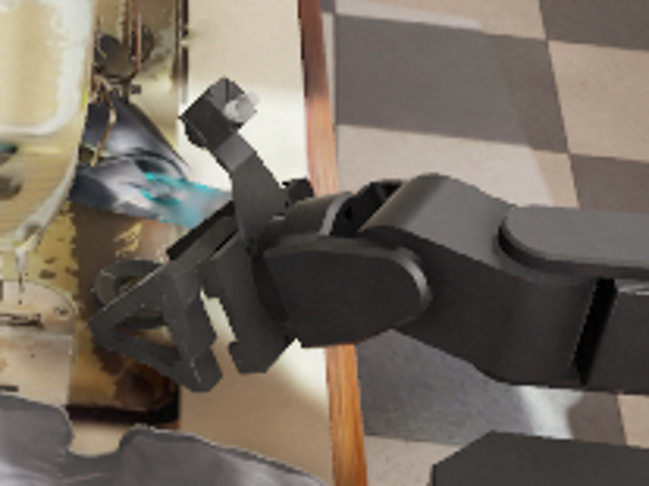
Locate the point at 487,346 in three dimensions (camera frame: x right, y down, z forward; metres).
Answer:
(0.076, 0.049, 0.883)

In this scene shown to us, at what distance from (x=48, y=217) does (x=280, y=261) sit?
4.79 inches

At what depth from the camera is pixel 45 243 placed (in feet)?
3.454

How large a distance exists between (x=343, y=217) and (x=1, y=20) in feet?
0.634

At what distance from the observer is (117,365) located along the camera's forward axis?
97.2 centimetres

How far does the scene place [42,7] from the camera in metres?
0.848

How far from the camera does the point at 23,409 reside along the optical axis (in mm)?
916

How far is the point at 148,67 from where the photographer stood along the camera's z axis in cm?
123.0

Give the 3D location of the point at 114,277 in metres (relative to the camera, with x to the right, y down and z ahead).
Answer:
(-0.116, 0.019, 1.022)

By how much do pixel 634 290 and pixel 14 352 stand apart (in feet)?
1.063

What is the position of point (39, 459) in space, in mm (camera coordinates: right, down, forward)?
(-137, 104, 886)

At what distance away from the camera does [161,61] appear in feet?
4.066

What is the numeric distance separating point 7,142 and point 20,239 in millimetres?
62

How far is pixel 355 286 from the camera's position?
2.918 ft

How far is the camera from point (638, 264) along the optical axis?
862 millimetres

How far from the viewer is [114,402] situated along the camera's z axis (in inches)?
37.30
